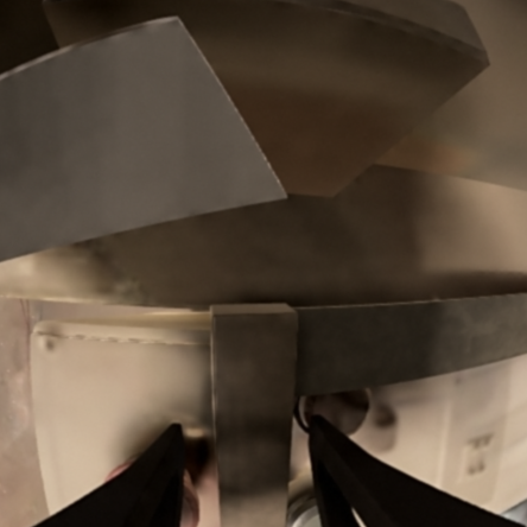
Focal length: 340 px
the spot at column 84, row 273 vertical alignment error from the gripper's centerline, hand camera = Up 0.05 m.
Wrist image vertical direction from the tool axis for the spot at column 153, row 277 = Up.
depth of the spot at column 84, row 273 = 0.11 m.
